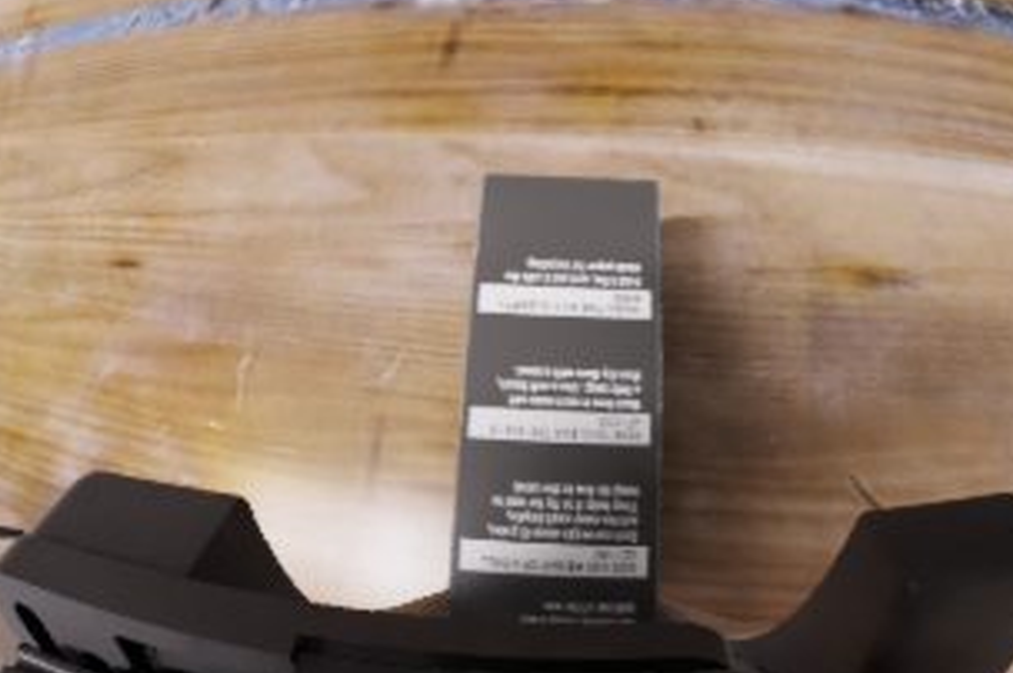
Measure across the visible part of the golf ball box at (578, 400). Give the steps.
Actual span ~ 4.3 cm
Edges: (460, 395), (662, 404)
Span in the image = sqrt((662 - 460)**2 + (404 - 395)**2) = 202 px
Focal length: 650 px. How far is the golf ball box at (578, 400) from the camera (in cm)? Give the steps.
Depth = focal length * actual span / span in the image = 650 * 4.3 / 202 = 13.8 cm
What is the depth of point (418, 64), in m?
0.24
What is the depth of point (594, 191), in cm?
15.6
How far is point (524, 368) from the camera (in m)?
0.14
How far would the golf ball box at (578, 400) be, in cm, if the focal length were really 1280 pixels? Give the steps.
Depth = focal length * actual span / span in the image = 1280 * 4.3 / 202 = 27.2 cm
